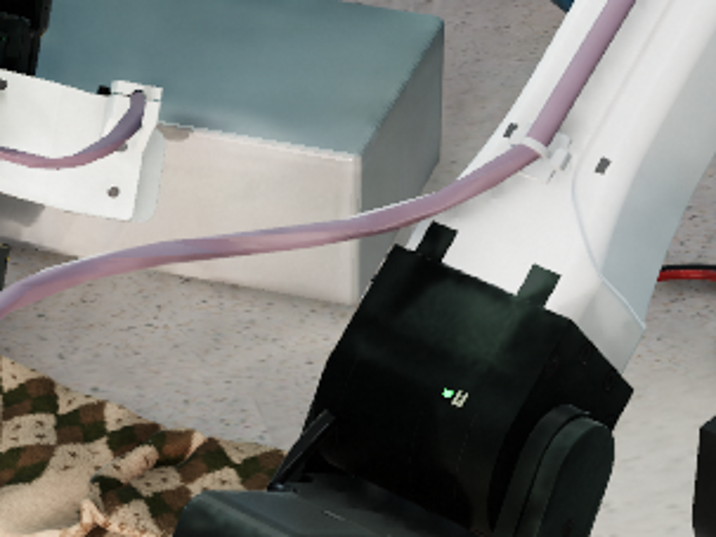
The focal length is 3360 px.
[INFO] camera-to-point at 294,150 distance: 5.1ft
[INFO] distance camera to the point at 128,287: 5.2ft
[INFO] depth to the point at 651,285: 3.3ft
